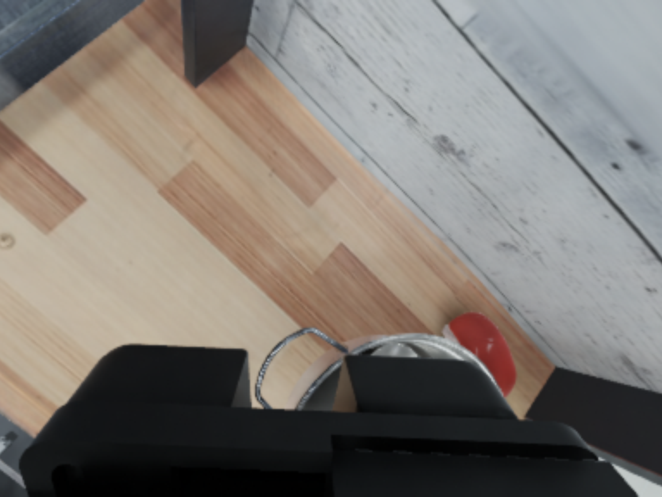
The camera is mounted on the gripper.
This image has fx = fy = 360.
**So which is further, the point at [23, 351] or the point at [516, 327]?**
the point at [516, 327]

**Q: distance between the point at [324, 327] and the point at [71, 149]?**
185 mm

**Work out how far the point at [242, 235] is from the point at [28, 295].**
121 mm

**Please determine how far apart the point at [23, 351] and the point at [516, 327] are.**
320 mm

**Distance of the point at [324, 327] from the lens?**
234 mm

